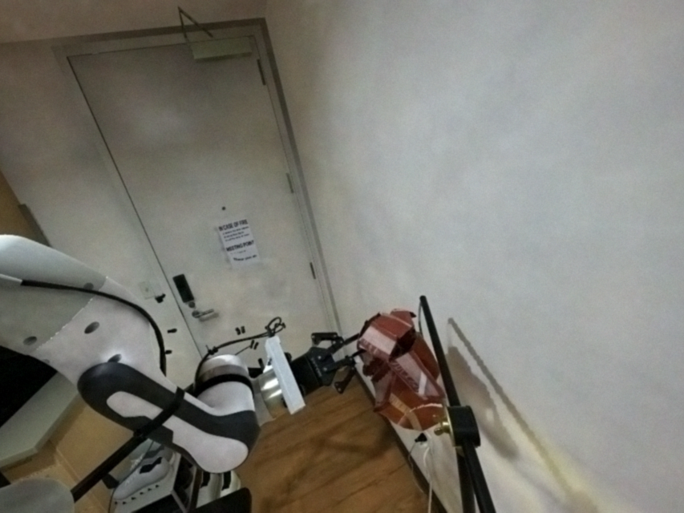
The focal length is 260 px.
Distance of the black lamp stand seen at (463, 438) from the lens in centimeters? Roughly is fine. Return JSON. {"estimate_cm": 33}
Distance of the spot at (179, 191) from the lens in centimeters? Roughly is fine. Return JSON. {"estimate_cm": 145}
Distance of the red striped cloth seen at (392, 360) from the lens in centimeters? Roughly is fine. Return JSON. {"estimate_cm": 50}
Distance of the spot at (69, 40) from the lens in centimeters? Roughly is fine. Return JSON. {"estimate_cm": 114}
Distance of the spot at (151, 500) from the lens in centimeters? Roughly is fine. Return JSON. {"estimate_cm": 117}
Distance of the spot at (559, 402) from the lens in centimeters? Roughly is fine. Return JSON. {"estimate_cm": 48}
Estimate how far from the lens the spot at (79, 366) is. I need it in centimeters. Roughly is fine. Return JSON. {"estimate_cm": 27}
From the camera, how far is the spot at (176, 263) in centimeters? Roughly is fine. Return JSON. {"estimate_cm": 153}
